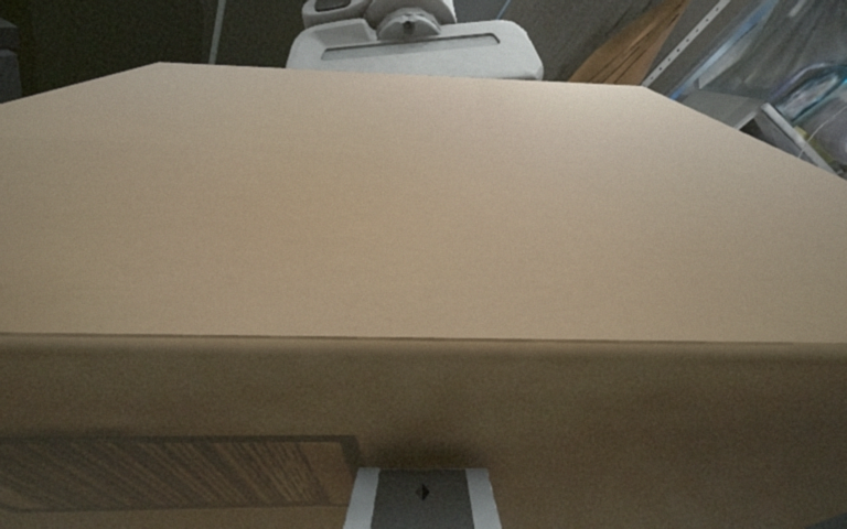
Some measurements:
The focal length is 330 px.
point (x=66, y=204) z-depth = 7.5cm
end effector tip to point (x=429, y=12) distance = 32.1cm
left/right shift for point (x=673, y=148) = right 9.4cm
axial distance tip to point (x=673, y=148) = 6.3cm
required lateral move for point (x=66, y=204) = left
